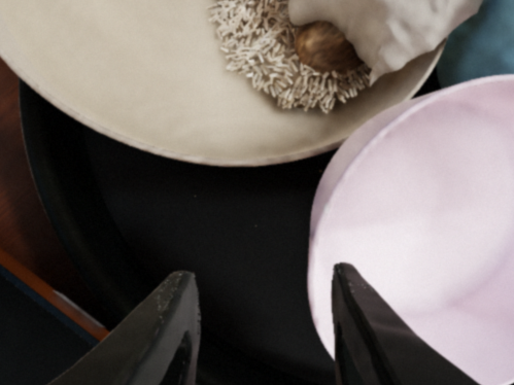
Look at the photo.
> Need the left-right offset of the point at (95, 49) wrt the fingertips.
0.078 meters left
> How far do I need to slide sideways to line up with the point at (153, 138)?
0.049 meters left
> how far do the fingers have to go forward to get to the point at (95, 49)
approx. 0.132 meters
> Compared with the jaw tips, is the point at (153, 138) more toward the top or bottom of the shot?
top
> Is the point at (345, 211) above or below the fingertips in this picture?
above
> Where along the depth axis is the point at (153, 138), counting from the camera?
approx. 0.174 meters
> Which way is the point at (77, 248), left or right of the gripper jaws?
left
